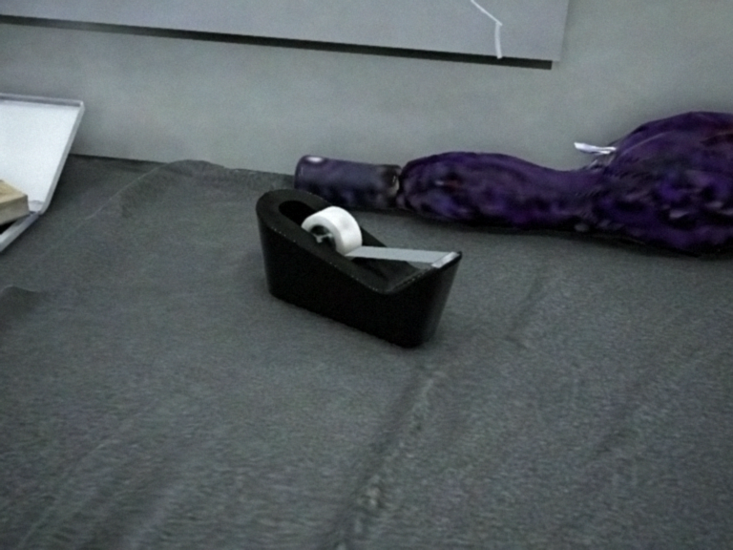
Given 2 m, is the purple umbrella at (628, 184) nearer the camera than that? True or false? True
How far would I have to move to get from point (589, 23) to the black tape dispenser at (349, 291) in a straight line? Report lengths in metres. 0.338
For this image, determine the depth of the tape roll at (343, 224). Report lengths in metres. 0.635
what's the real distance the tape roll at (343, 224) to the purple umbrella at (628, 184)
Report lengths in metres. 0.253
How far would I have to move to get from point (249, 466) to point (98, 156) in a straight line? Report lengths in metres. 0.488
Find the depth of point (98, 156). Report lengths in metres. 0.899
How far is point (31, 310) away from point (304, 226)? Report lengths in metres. 0.198
